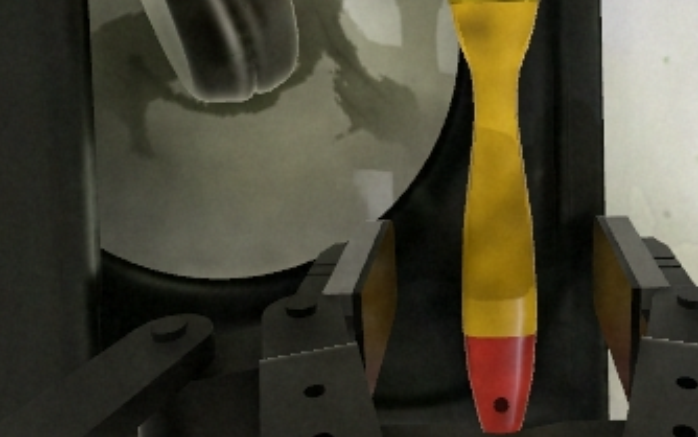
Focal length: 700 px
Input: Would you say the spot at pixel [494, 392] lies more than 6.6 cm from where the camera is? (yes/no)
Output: yes
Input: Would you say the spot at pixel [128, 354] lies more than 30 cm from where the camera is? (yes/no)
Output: no
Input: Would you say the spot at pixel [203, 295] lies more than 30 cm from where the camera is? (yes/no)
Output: no
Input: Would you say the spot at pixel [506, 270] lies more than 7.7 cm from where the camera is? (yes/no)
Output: yes
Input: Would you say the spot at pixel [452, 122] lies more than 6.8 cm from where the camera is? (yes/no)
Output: yes
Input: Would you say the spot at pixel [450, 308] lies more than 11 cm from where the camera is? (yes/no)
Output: yes
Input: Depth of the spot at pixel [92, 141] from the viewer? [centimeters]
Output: 17.1 cm
